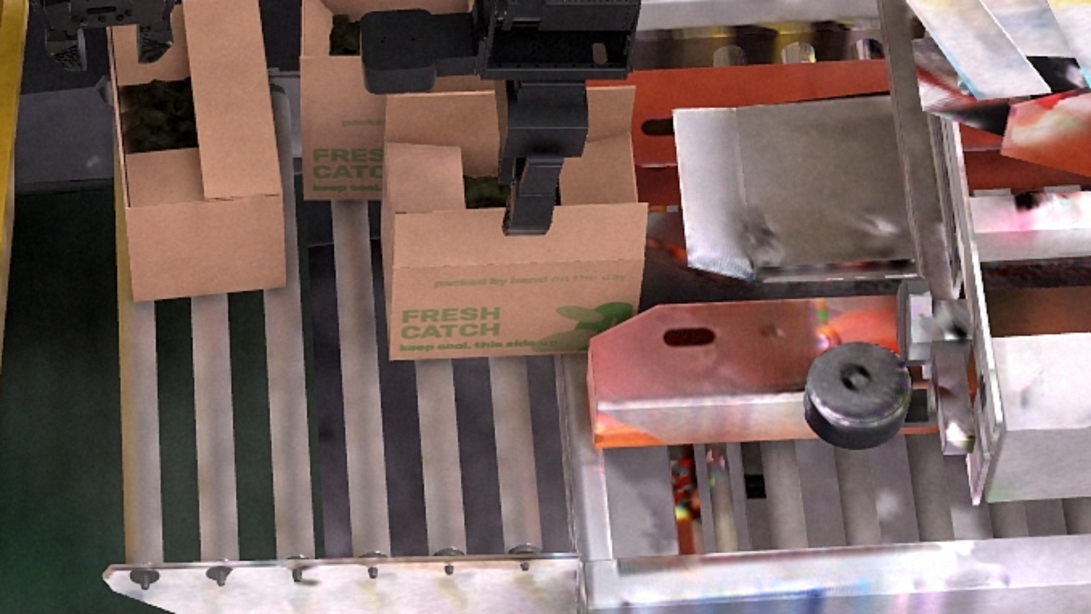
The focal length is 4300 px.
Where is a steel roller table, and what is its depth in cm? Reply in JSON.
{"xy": [254, 589], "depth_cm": 305.4}
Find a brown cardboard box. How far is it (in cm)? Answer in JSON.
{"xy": [219, 188], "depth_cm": 304.2}
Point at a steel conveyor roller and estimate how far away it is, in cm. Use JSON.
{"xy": [370, 523], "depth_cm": 303.8}
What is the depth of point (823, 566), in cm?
301.4
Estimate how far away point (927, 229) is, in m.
2.955
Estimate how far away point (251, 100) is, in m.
3.084
